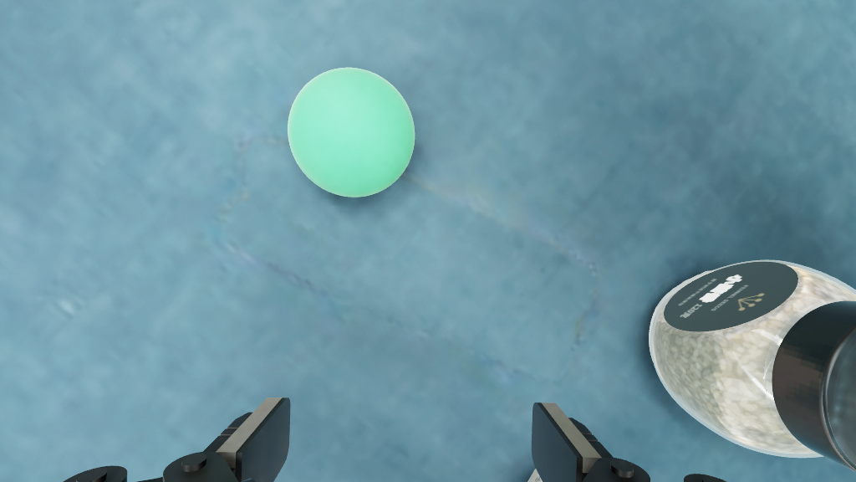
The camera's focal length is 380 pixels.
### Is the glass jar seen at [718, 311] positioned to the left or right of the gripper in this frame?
right

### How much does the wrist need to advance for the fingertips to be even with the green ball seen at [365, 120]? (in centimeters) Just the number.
2.9

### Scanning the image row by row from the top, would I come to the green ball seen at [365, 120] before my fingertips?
yes

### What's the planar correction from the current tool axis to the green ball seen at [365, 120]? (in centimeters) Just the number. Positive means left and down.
[2.1, -11.8]

